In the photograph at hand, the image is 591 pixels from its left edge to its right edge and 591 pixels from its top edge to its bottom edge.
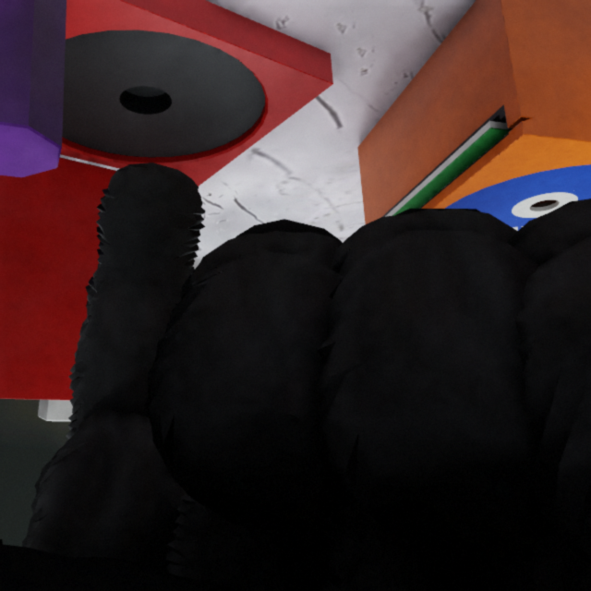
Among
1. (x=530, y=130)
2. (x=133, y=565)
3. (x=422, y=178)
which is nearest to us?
(x=133, y=565)

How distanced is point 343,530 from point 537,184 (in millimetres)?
295

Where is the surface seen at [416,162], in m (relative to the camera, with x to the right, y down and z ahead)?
(0.064, -0.070, 0.360)

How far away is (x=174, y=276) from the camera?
0.449 feet

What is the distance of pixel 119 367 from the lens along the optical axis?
124 mm

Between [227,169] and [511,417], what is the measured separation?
0.43m

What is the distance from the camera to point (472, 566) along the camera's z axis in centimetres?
7.6

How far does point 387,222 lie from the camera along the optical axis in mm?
65

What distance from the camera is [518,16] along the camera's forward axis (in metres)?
0.29

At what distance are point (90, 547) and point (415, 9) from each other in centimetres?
29.0

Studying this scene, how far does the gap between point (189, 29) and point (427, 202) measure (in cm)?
14.2

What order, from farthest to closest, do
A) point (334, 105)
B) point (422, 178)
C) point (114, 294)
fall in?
point (334, 105) → point (422, 178) → point (114, 294)

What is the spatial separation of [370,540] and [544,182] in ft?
0.97

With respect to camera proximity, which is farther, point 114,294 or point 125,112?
point 125,112

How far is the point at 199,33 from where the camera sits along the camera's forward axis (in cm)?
29.4

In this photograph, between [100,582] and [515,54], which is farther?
[515,54]

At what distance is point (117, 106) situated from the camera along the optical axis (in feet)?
1.16

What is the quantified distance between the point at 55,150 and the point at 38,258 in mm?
262

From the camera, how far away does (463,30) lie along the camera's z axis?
32.0 centimetres

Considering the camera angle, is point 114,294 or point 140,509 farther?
point 114,294

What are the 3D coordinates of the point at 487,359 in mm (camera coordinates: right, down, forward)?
(12, 4, 41)

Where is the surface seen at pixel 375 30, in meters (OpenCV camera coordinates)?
(0.038, -0.127, 0.329)

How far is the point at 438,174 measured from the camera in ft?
1.08
